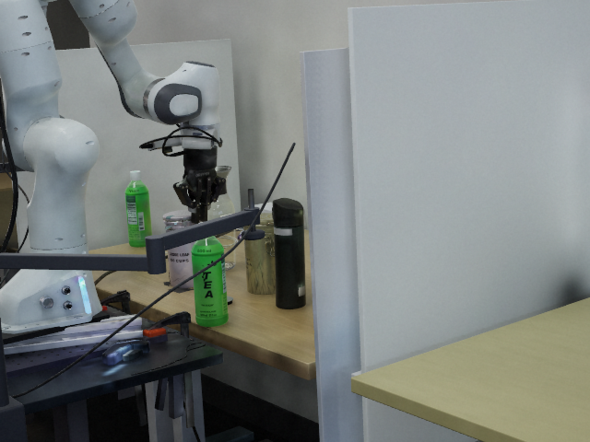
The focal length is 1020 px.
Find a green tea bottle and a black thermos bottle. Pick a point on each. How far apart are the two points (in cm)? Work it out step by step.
Green tea bottle: pixel (139, 203), depth ≈ 279.1 cm
Black thermos bottle: pixel (289, 250), depth ≈ 211.7 cm
Difference across the image ≈ 42.5 cm
Depth difference = 279.1 - 211.7 = 67.4 cm
Total distance = √(difference across the image² + depth difference²) = √(42.5² + 67.4²) = 79.7 cm
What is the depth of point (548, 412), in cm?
153.8
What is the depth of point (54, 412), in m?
2.08
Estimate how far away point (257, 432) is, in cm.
342.5
